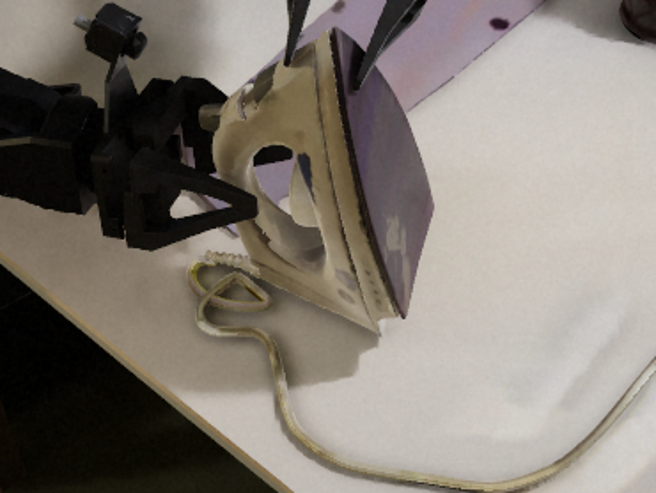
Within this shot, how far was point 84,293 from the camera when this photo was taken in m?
0.947

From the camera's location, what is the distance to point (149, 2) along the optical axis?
1.113m

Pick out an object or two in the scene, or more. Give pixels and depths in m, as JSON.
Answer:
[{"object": "cream iron cord", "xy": [396, 474], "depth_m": 0.865}, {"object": "white steam iron", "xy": [307, 105], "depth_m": 0.771}]

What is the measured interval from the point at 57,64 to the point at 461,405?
425 millimetres

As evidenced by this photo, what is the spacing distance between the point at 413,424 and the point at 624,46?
0.384 meters

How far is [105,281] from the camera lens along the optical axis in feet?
3.129

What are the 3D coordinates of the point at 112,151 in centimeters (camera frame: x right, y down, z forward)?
(-13.5, -6.0, 85.3)

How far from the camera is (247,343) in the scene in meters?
0.927

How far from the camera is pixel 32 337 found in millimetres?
1664

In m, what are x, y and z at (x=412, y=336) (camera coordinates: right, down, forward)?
(0.057, 0.061, 0.933)

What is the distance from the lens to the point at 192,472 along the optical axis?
1740mm

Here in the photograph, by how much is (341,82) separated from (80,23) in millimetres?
191

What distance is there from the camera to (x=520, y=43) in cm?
109.4

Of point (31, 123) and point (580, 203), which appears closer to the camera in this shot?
point (31, 123)

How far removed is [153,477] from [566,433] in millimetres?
942

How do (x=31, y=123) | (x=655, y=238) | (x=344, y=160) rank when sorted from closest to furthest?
(x=344, y=160) < (x=31, y=123) < (x=655, y=238)

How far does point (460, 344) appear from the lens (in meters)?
0.930

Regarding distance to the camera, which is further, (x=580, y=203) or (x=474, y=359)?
(x=580, y=203)
